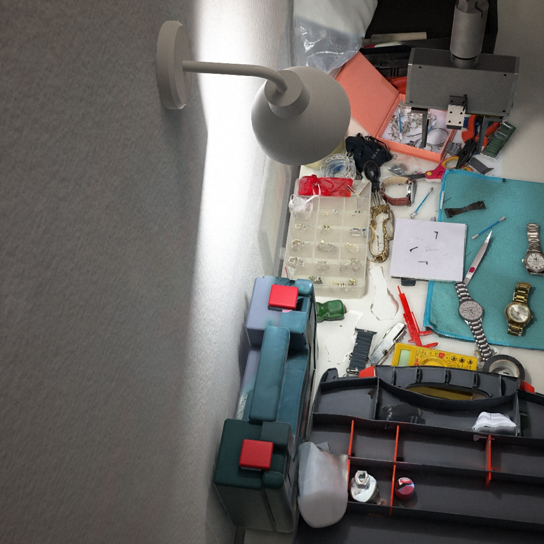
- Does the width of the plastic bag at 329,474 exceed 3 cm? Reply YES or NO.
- YES.
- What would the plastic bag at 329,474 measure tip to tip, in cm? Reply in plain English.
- I'd say 11 cm.
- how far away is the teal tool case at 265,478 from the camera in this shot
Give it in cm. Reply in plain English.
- The camera is 92 cm from the teal tool case at 265,478.
